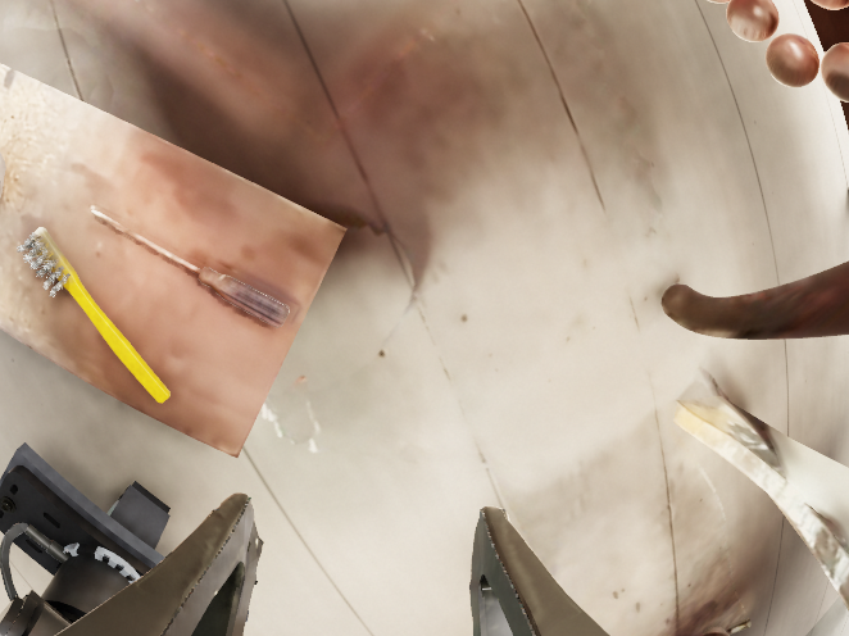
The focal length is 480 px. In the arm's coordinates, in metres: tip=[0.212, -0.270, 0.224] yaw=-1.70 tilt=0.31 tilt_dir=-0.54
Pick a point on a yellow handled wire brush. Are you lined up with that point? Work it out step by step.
Yellow handled wire brush: at (57, 264)
Where the gripper would land: (336, 299)
Gap right in the image ≈ -0.176 m
Gap up in the image ≈ 0.032 m
Image right, in the arm's axes = (cos(yaw), sin(yaw)) = (cos(-1.70), sin(-1.70)) = (-0.129, -0.992)
Image up, in the arm's axes = (-sin(yaw), cos(yaw)) = (0.992, -0.129)
Move = gap right × image right + gap up × image up = -0.176 × (-0.129, -0.992) + 0.032 × (0.992, -0.129) = (0.054, 0.170) m
Target = tip + move = (0.212, -0.270) + (0.054, 0.170) = (0.266, -0.100) m
Length of the move = √(0.054² + 0.170²) = 0.178 m
Lined up (within 0.02 m)? 0.178 ≥ 0.02, so no
